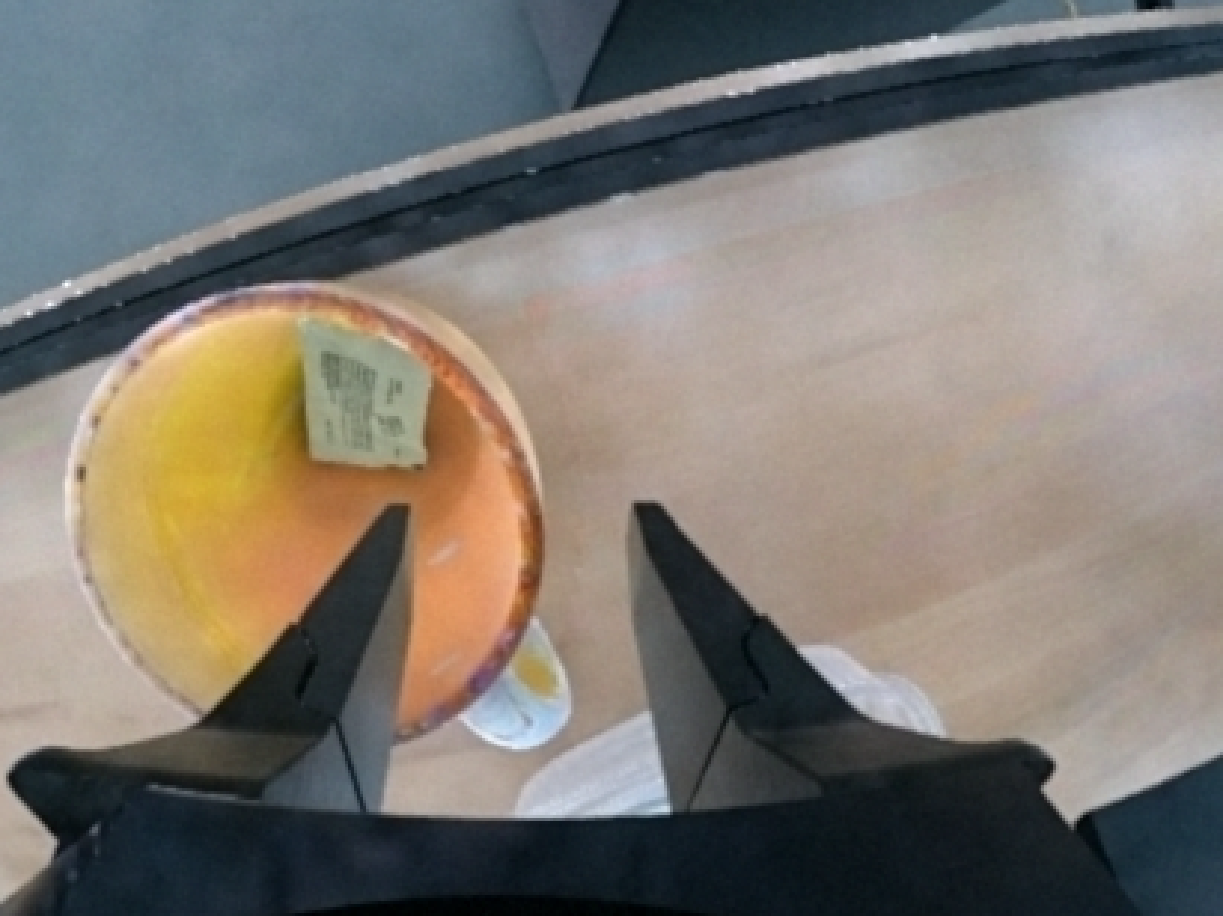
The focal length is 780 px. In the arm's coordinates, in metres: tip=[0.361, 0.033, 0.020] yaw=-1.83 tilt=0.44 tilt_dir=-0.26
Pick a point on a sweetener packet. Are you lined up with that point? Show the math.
Sweetener packet: pixel (349, 385)
Where the gripper would land: (520, 508)
Offset right in the image ≈ -0.040 m
Offset up in the image ≈ 0.014 m
Image right, in the arm's axes = (cos(yaw), sin(yaw)) = (cos(-1.83), sin(-1.83)) = (-0.256, -0.967)
Image up, in the arm's axes = (-sin(yaw), cos(yaw)) = (0.967, -0.256)
Move = offset right * image right + offset up * image up = -0.040 * (-0.256, -0.967) + 0.014 * (0.967, -0.256) = (0.024, 0.035) m
Target = tip + move = (0.361, 0.033) + (0.024, 0.035) = (0.385, 0.068) m
Length of the move = sqrt(0.024^2 + 0.035^2) = 0.042 m
Lined up (within 0.02 m)? 0.042 >= 0.02, so no
